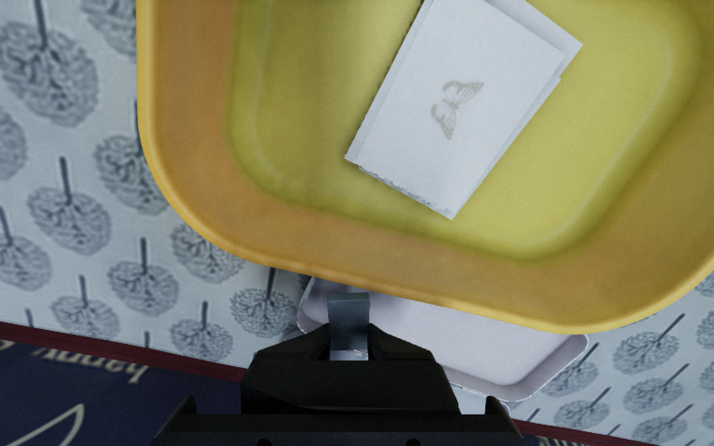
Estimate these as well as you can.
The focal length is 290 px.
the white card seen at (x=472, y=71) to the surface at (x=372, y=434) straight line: 0.154 m.
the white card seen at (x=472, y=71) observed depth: 0.139 m.
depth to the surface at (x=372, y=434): 0.076 m.
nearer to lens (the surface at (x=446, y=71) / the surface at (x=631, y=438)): The surface at (x=446, y=71).
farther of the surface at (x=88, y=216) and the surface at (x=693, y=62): The surface at (x=88, y=216).
